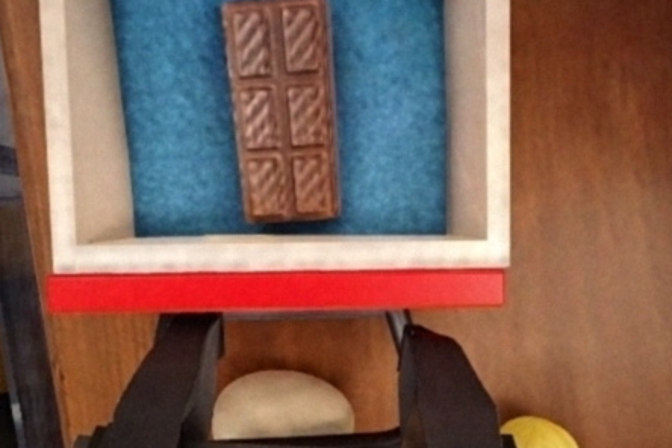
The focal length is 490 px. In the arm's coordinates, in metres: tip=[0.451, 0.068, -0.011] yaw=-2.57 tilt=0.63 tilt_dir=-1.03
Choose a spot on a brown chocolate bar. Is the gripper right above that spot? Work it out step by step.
Brown chocolate bar: at (276, 177)
Where the gripper would land: (310, 317)
Gap right in the image ~ -0.011 m
Gap up in the image ~ 0.044 m
Image right, in the arm's axes = (cos(yaw), sin(yaw)) = (cos(-2.57), sin(-2.57)) = (-0.841, -0.541)
Image up, in the arm's axes = (-sin(yaw), cos(yaw)) = (0.541, -0.841)
Move = gap right * image right + gap up * image up = -0.011 * (-0.841, -0.541) + 0.044 * (0.541, -0.841) = (0.033, -0.031) m
Target = tip + move = (0.451, 0.068) + (0.033, -0.031) = (0.484, 0.037) m
Distance to move = sqrt(0.033**2 + (-0.031)**2) = 0.045 m
Lined up (within 0.02 m)? 0.045 >= 0.02, so no
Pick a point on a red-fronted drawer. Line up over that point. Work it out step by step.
Red-fronted drawer: at (80, 121)
Where the gripper would land: (310, 317)
Gap right in the image ~ -0.058 m
Gap up in the image ~ 0.056 m
Image right, in the arm's axes = (cos(yaw), sin(yaw)) = (cos(-2.57), sin(-2.57)) = (-0.841, -0.541)
Image up, in the arm's axes = (-sin(yaw), cos(yaw)) = (0.541, -0.841)
Move = gap right * image right + gap up * image up = -0.058 * (-0.841, -0.541) + 0.056 * (0.541, -0.841) = (0.079, -0.016) m
Target = tip + move = (0.451, 0.068) + (0.079, -0.016) = (0.530, 0.052) m
Distance to move = sqrt(0.079**2 + (-0.016)**2) = 0.081 m
Lined up to begin with (within 0.02 m)? 0.081 >= 0.02, so no
